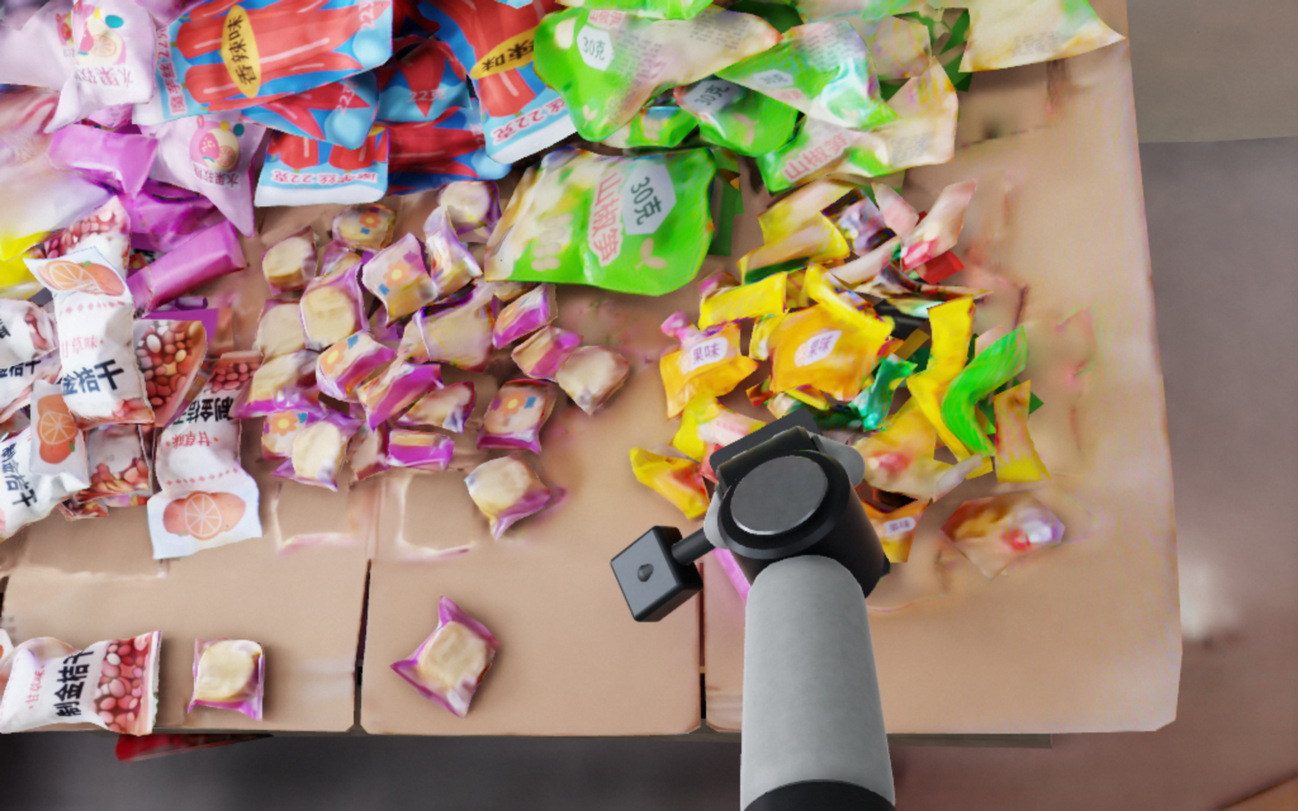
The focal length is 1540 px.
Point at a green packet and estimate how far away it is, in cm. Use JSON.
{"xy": [642, 232], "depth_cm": 102.7}
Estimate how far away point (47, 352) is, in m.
1.08
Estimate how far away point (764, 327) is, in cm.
99.8
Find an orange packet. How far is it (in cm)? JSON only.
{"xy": [693, 363], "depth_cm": 100.6}
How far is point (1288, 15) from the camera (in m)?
1.30
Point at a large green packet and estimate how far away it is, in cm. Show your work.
Location: (815, 86)
Edge pixels: (801, 111), (841, 20)
Apparent size = √((841 - 801)² + (111 - 20)²) = 99 px
Physical size ≈ 6.6 cm
Depth = focal length · physical size / apparent size = 1540 · 6.6 / 99 = 102.7 cm
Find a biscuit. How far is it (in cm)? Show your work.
Location: (327, 458)
Edge pixels: (303, 482), (331, 408)
Apparent size = √((331 - 303)² + (482 - 408)²) = 79 px
Physical size ≈ 5.3 cm
Depth = focal length · physical size / apparent size = 1540 · 5.3 / 79 = 103.3 cm
